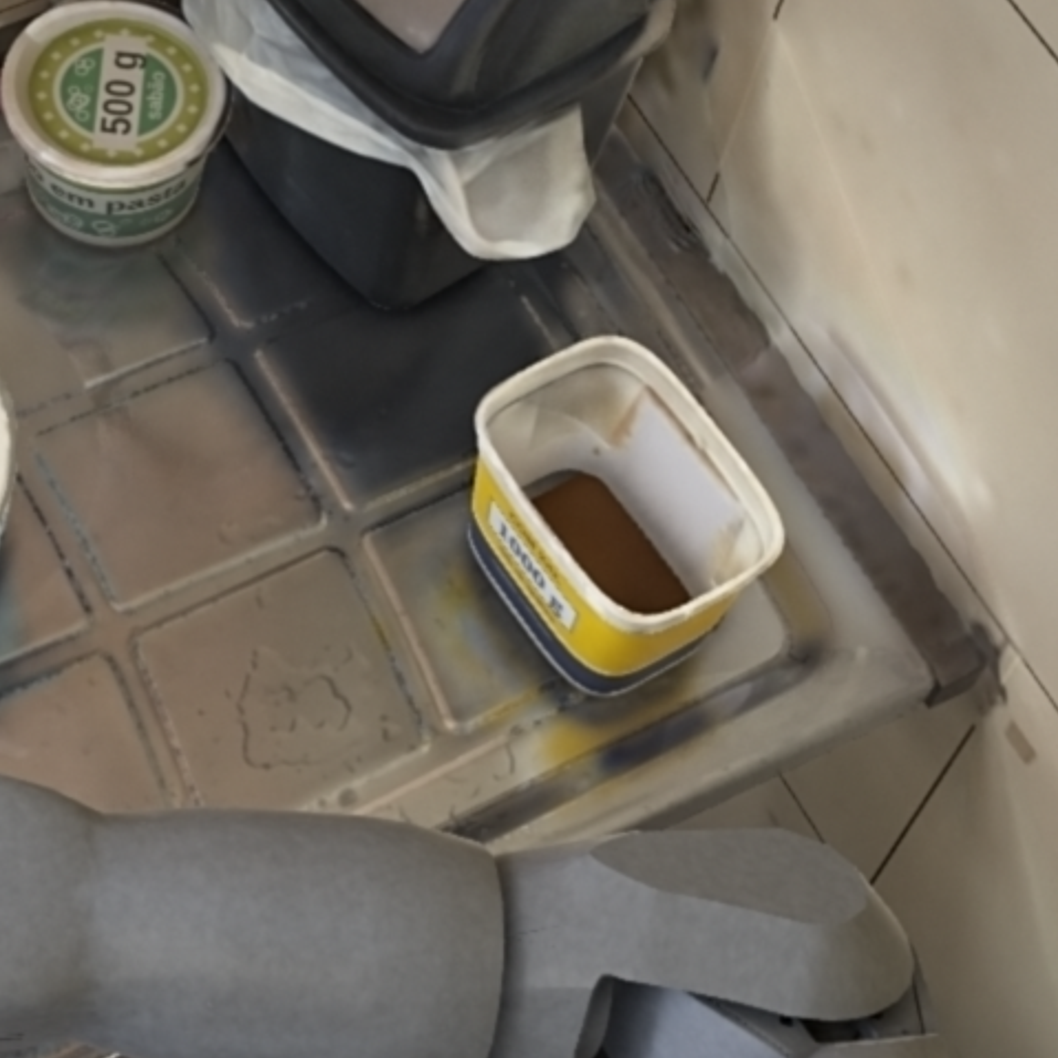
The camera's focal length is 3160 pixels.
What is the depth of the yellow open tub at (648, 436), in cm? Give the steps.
Physical span ~ 16.5 cm
Opposite edges: (508, 377), (704, 638)
Span in the image = sqrt((704 - 508)**2 + (638 - 377)**2) = 326 px
Depth = focal length * physical span / span in the image = 3160 * 16.5 / 326 = 159.9 cm
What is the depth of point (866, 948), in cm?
120.2
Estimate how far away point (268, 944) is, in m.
1.174
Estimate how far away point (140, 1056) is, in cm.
119.7
